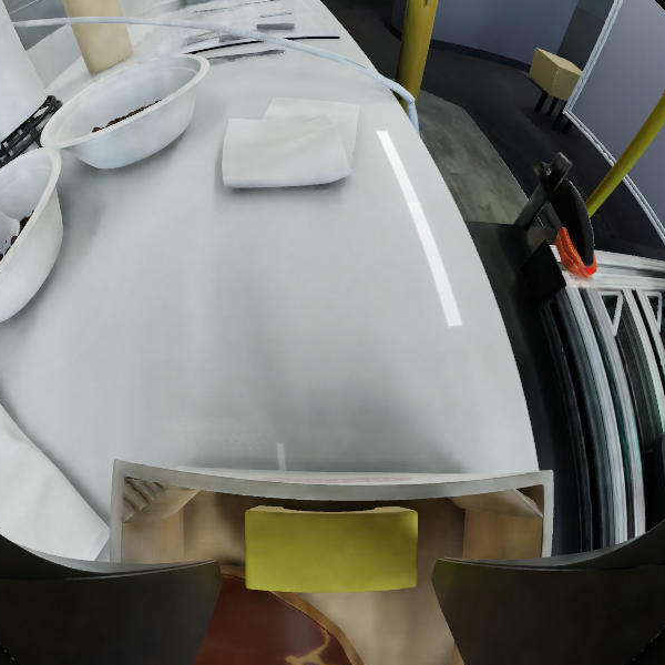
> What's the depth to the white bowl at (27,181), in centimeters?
About 16.4 centimeters.
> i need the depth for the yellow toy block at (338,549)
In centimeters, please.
About 9.5 centimeters.
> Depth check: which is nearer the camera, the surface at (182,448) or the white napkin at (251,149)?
The surface at (182,448).
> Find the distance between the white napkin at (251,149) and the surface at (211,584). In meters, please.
About 0.238 meters.
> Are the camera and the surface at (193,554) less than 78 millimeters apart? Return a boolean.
False
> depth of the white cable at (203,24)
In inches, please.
About 8.0 inches.
